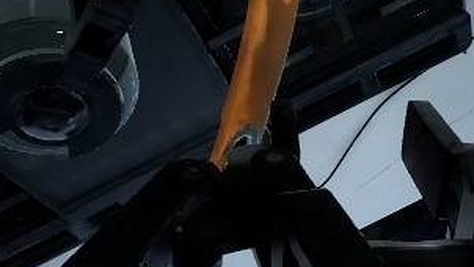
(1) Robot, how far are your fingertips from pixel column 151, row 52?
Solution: 13.3 inches
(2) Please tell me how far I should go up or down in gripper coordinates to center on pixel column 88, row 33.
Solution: down by 0.6 inches
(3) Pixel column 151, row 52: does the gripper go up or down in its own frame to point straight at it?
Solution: down
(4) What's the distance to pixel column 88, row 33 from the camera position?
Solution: 13.3 inches
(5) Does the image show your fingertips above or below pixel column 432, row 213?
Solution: above
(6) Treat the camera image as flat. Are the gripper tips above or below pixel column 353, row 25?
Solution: below
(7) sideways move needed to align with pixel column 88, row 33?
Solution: left by 5.3 inches
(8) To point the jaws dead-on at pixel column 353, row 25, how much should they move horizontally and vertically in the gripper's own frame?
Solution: right by 3.2 inches and down by 2.8 inches
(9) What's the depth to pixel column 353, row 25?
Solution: 22.7 inches
